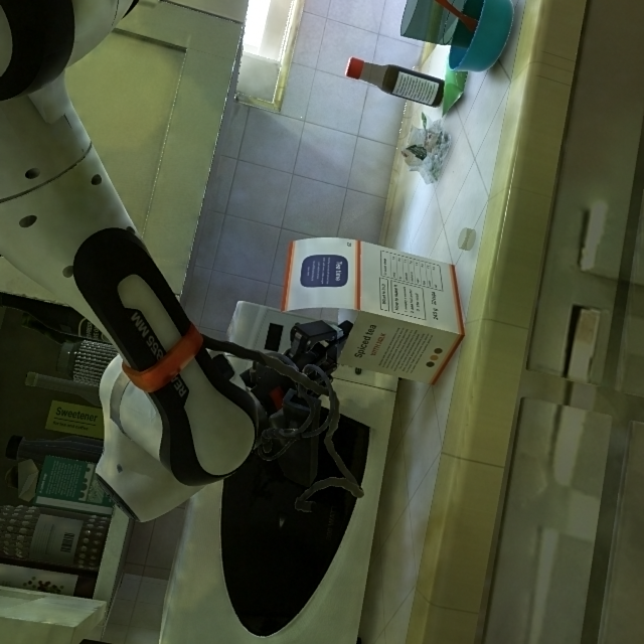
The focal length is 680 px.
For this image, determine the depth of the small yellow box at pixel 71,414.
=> 111.2 cm.
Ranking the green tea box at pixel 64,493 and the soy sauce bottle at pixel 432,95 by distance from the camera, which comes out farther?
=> The soy sauce bottle.
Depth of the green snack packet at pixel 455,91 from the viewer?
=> 103.1 cm.
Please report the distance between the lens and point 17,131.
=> 46.6 cm.
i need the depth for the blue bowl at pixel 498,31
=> 87.0 cm.
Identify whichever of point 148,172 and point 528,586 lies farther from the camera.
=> Point 148,172.
